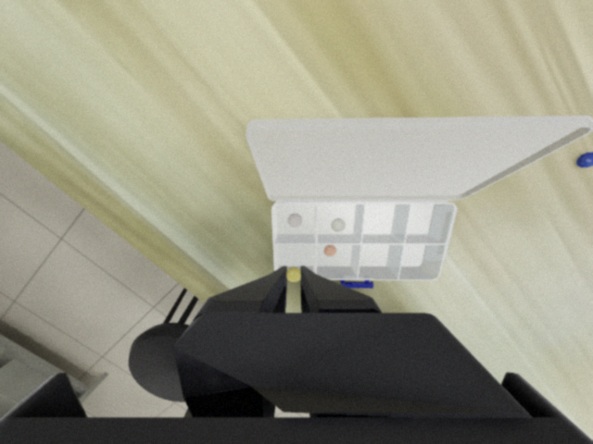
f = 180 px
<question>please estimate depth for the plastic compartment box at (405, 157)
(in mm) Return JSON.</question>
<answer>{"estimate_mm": 89}</answer>
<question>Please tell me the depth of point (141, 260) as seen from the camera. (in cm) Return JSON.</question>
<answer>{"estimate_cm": 100.1}</answer>
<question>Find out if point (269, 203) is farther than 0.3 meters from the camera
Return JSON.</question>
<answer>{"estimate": false}</answer>
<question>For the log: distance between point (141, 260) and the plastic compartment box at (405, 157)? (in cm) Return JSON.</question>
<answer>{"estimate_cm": 131.8}</answer>
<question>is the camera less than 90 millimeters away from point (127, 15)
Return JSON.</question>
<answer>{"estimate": false}</answer>
